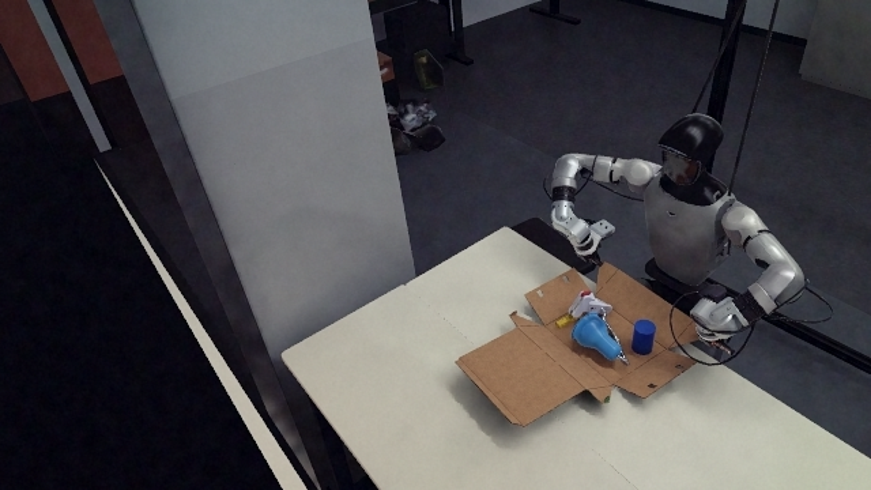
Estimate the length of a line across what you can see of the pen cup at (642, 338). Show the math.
Physical size ≈ 8.9 cm
Edges: (640, 354), (646, 320)
Apparent size = sqrt((646 - 640)^2 + (354 - 320)^2) = 35 px
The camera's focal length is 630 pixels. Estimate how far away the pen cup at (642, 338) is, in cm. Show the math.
Depth = focal length * physical size / apparent size = 630 * 8.9 / 35 = 160.2 cm
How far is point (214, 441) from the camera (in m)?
2.40
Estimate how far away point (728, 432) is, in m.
1.36
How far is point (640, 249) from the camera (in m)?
3.05
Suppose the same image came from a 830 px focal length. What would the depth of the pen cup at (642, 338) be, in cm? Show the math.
Depth = focal length * physical size / apparent size = 830 * 8.9 / 35 = 211.1 cm
